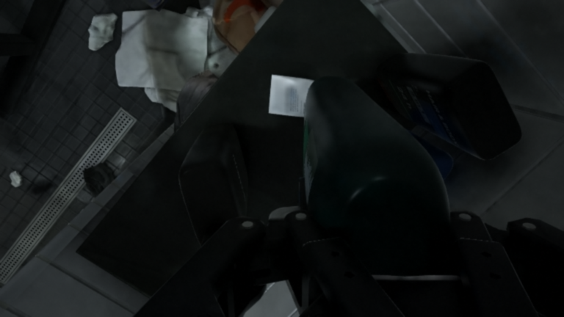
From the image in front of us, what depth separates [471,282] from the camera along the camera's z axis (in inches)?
3.36

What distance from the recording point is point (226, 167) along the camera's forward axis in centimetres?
29.0

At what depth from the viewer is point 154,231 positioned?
446 mm

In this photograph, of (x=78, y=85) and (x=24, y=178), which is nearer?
(x=78, y=85)

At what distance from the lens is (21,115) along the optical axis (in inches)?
50.88

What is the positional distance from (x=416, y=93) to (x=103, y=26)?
121.0 cm

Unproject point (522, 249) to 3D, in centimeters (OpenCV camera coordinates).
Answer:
(7.7, 2.9, 11.5)

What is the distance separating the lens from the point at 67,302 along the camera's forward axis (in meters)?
0.390

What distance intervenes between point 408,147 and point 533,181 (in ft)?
0.621

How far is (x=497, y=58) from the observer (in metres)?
0.265

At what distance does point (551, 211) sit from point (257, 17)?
3.106ft

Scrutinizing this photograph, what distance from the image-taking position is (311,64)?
1.303 feet

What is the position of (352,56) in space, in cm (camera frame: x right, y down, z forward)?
(7.9, -11.3, 39.8)

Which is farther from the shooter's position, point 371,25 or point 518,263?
point 371,25

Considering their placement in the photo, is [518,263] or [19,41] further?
[19,41]

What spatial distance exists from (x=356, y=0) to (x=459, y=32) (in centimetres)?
13.7

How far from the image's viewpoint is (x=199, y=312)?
0.081 metres
